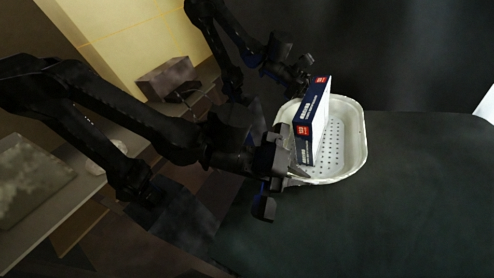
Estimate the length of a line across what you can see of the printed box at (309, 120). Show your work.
Physical size ≈ 21.4 cm
Endpoints: (297, 161), (324, 75)
Size in the image = √((324 − 297)² + (161 − 75)²) = 90 px
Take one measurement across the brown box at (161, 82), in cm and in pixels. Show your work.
Physical size ≈ 40.8 cm
Endpoints: (143, 94), (192, 65)
Size in the image = √((192 − 143)² + (94 − 65)²) = 57 px
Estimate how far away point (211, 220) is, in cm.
64.4
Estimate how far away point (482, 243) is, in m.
0.257
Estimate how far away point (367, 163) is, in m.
0.395
